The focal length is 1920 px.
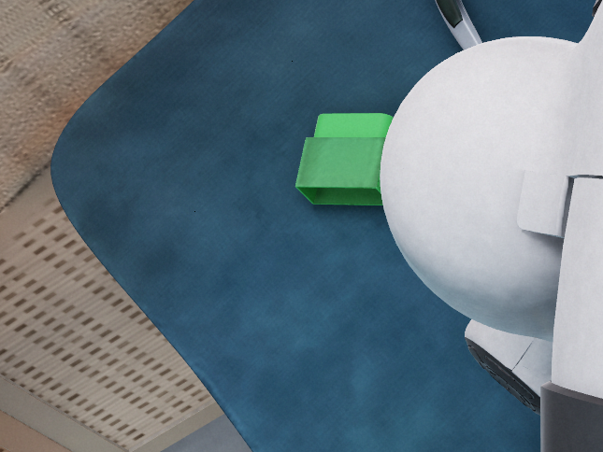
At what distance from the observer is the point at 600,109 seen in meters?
0.574

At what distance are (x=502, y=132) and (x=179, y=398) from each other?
146.4cm

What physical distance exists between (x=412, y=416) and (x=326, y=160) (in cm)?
18.6

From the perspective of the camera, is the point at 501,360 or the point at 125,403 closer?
the point at 501,360

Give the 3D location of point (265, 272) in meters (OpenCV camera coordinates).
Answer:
(-0.024, 0.031, 1.308)

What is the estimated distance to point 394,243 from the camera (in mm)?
1275

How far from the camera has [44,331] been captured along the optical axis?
1866 mm

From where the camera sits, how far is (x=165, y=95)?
1407 millimetres

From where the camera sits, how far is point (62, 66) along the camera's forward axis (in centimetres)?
159.2

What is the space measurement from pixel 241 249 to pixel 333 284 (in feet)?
0.258

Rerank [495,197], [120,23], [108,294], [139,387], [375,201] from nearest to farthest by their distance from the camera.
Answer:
1. [495,197]
2. [375,201]
3. [120,23]
4. [108,294]
5. [139,387]

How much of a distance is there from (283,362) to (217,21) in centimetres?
28.4

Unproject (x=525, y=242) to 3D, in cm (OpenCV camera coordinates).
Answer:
(7.3, 0.5, 62.2)

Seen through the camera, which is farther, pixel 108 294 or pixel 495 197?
pixel 108 294

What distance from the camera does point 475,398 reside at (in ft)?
3.953

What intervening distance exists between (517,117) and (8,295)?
123.1cm

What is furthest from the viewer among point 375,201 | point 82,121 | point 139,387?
point 139,387

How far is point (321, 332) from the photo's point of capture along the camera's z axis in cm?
127.1

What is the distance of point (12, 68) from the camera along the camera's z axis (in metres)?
1.574

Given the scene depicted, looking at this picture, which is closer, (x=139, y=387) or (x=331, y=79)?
(x=331, y=79)

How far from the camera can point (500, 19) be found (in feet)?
4.300

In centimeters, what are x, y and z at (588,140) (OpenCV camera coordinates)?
(8.7, -2.6, 57.9)

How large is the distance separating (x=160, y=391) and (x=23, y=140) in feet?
1.541
